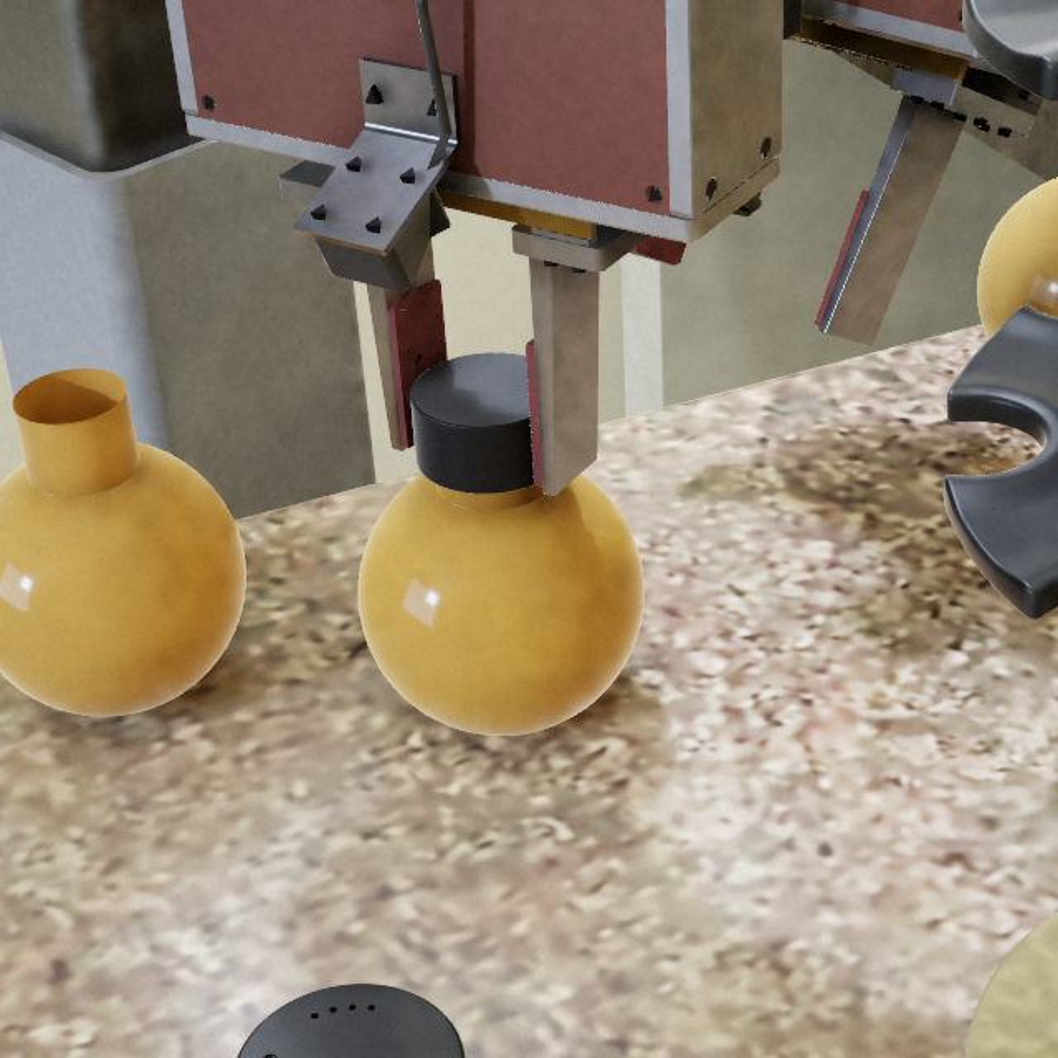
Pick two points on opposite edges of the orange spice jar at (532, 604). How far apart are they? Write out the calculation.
True size ≈ 7.9 cm
Edges: (359, 606), (644, 603)
Size in pixels = √((644 - 359)² + (606 - 603)²) = 285 px
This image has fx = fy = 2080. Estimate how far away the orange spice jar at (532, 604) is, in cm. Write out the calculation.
Depth = focal length × true size / size in pixels = 2080 × 7.9 / 285 = 57.7 cm
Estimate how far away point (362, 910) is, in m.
0.540
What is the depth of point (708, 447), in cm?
72.4
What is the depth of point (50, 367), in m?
1.046
